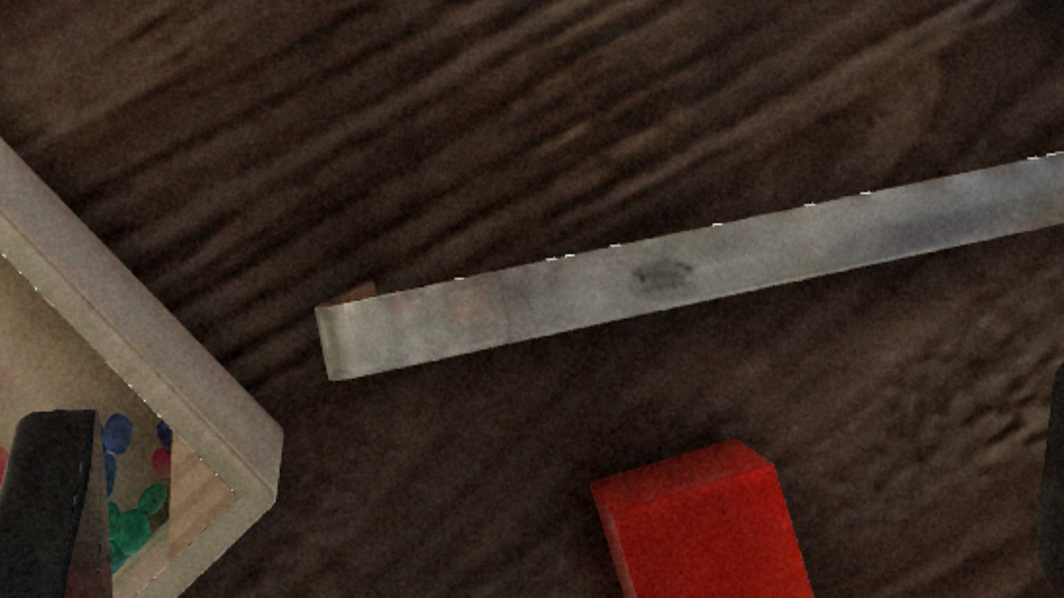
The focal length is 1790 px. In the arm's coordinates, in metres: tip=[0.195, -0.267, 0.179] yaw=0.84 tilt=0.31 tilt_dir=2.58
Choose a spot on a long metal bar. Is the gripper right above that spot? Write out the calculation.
Long metal bar: pixel (894, 228)
Where the gripper would land: (464, 311)
Gap right in the image ≈ 0.074 m
Gap up in the image ≈ 0.010 m
Image right, in the arm's axes = (cos(yaw), sin(yaw)) = (cos(0.84), sin(0.84)) = (0.667, 0.745)
Image up, in the arm's axes = (-sin(yaw), cos(yaw)) = (-0.745, 0.667)
Move = gap right · image right + gap up · image up = 0.074 · (0.667, 0.745) + 0.010 · (-0.745, 0.667) = (0.042, 0.062) m
New position = tip + move = (0.195, -0.267) + (0.042, 0.062) = (0.237, -0.205) m
Distance to move = √(0.042² + 0.062²) = 0.075 m
Lined up (within 0.02 m)? 0.075 ≥ 0.02, so no
